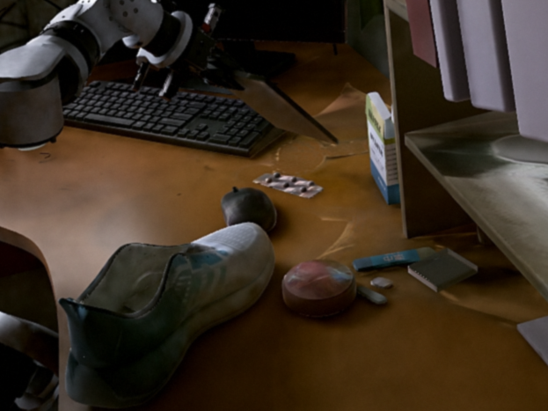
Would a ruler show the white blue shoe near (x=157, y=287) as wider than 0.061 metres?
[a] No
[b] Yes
[b]
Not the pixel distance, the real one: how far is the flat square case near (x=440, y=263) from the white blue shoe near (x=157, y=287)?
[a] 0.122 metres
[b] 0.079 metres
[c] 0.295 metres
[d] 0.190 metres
[c]
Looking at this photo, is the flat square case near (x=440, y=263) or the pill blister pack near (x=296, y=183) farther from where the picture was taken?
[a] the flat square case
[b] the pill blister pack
[b]
